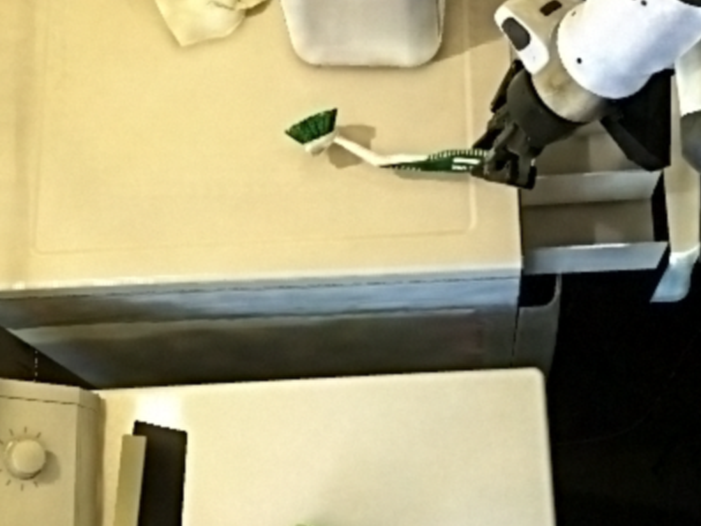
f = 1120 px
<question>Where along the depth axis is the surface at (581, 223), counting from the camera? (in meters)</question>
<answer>about 1.31 meters</answer>
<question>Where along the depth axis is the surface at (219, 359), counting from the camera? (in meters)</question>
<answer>about 1.56 meters</answer>
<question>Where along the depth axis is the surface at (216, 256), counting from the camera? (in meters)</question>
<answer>about 1.22 meters</answer>
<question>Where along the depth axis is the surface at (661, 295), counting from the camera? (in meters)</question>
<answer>about 1.29 meters</answer>
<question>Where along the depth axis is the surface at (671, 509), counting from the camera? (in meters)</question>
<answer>about 2.07 meters</answer>
